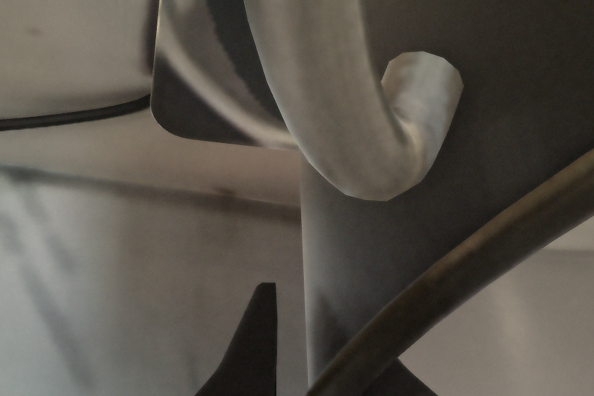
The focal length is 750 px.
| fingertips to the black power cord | 0.331 meters |
